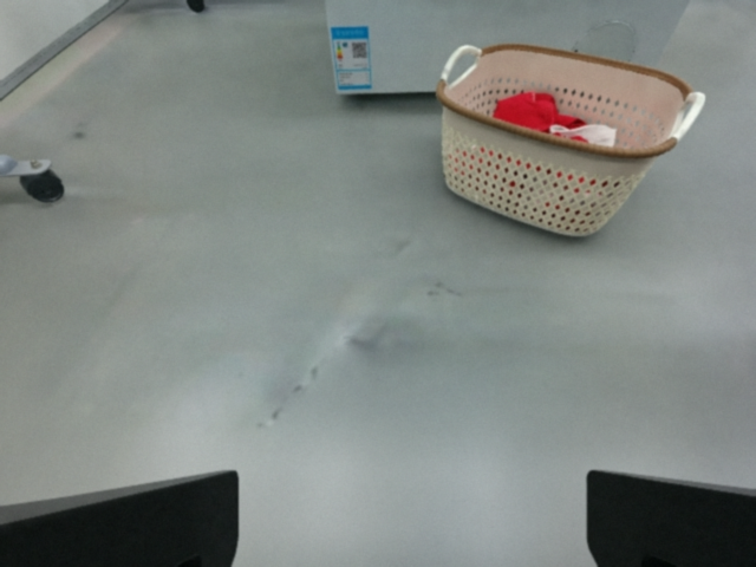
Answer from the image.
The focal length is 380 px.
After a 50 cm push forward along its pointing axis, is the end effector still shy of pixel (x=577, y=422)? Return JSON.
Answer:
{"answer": false}
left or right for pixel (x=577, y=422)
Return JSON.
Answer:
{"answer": "right"}
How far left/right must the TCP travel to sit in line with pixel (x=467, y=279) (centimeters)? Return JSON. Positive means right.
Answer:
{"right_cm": 11.0}
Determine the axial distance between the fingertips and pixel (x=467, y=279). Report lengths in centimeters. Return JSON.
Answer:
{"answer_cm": 42.6}
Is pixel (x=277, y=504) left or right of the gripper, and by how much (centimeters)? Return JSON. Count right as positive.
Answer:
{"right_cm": -9.8}
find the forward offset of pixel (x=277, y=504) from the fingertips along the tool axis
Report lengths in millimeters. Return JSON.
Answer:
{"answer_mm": 275}
